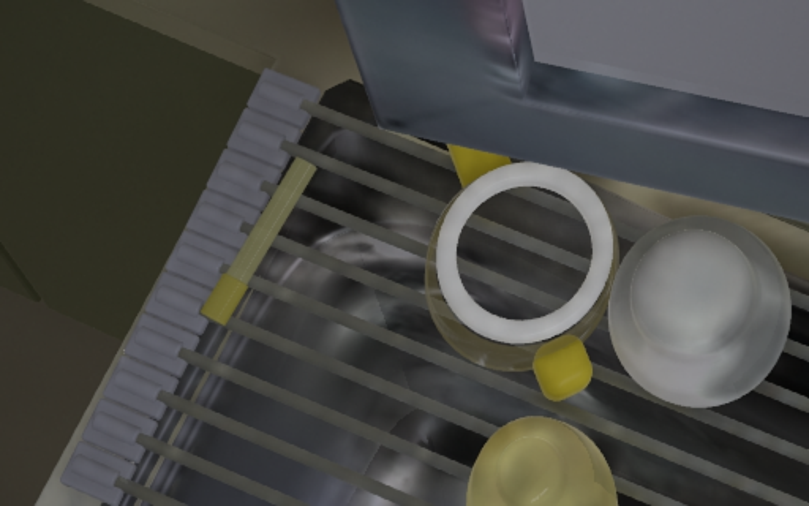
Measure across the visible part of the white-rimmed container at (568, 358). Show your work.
Physical span: about 7.6 cm
Edges: (426, 256), (609, 296)
Apparent span = sqrt((609 - 426)^2 + (296 - 256)^2) = 187 px
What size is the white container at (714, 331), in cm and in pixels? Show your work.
Physical span: about 7.6 cm
Edges: (656, 396), (742, 226)
Apparent span = sqrt((742 - 656)^2 + (396 - 226)^2) = 191 px
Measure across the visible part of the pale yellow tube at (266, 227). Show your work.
Physical span: about 7.8 cm
Edges: (212, 319), (306, 161)
Apparent span = sqrt((306 - 212)^2 + (319 - 161)^2) = 184 px
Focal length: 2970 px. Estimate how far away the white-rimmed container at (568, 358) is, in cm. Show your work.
Distance = focal length * physical span / apparent span = 2970 * 7.6 / 187 = 120.7 cm
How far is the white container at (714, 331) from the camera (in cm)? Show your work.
Distance = focal length * physical span / apparent span = 2970 * 7.6 / 191 = 118.2 cm
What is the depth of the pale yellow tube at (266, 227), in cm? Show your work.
Distance = focal length * physical span / apparent span = 2970 * 7.8 / 184 = 125.9 cm
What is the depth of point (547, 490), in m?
1.136
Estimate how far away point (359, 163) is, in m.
1.257
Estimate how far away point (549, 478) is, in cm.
113.7
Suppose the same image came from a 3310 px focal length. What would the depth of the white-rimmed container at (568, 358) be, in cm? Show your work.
Distance = focal length * physical span / apparent span = 3310 * 7.6 / 187 = 134.5 cm
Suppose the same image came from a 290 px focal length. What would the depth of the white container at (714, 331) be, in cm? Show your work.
Distance = focal length * physical span / apparent span = 290 * 7.6 / 191 = 11.5 cm
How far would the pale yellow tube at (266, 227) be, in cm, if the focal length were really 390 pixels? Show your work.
Distance = focal length * physical span / apparent span = 390 * 7.8 / 184 = 16.5 cm
